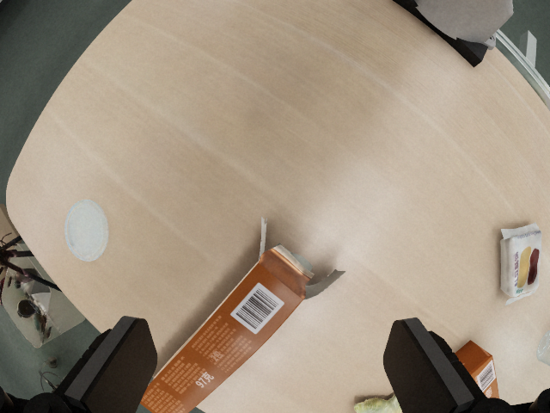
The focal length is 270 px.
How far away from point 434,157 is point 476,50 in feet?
0.640

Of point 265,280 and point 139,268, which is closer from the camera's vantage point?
point 265,280

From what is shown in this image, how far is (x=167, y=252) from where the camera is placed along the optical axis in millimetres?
264

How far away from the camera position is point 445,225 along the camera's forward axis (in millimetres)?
266

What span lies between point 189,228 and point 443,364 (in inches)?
9.97

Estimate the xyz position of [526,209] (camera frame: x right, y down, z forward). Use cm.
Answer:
(37.0, 0.4, 26.7)

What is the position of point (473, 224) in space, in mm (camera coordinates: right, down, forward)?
(246, 22, 266)

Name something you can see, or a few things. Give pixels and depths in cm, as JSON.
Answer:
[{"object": "opened box", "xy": [242, 330], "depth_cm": 20.8}, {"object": "white packaged snack cake", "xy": [527, 244], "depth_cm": 23.3}, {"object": "round disc", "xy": [84, 240], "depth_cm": 26.2}]

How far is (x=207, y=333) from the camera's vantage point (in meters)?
0.208

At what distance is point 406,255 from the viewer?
264mm

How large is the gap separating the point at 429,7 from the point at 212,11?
295 millimetres

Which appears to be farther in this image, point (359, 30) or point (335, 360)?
point (359, 30)

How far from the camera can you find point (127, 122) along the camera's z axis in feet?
0.892

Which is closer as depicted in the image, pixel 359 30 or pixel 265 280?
pixel 265 280

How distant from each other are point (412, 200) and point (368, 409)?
0.253 meters

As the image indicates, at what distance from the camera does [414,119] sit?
273 millimetres

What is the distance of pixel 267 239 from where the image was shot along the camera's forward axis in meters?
0.265

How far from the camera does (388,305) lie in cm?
26.1
